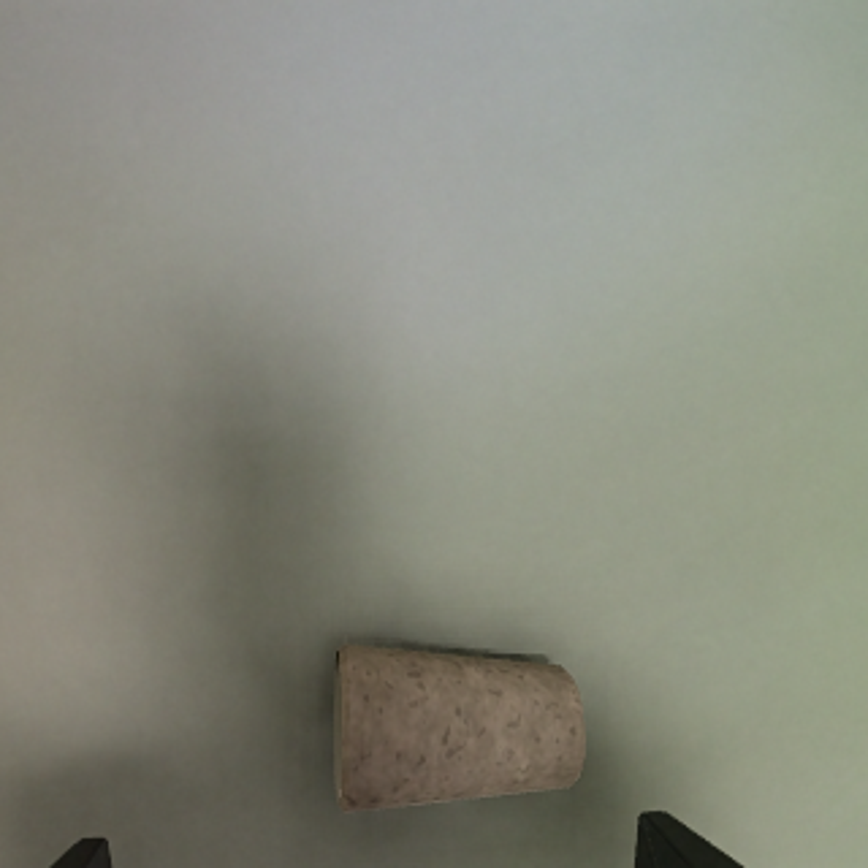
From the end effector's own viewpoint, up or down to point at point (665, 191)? Up from the camera's view.
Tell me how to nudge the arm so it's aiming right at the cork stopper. The offset is 2 mm right and 7 mm up.
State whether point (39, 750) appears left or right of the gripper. Left!
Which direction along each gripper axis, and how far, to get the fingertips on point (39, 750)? In the end effector's own frame, reaching point (39, 750) takes a move of 51 mm left, 12 mm down and 37 mm forward.
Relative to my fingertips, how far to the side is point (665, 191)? From here, 42 mm right.
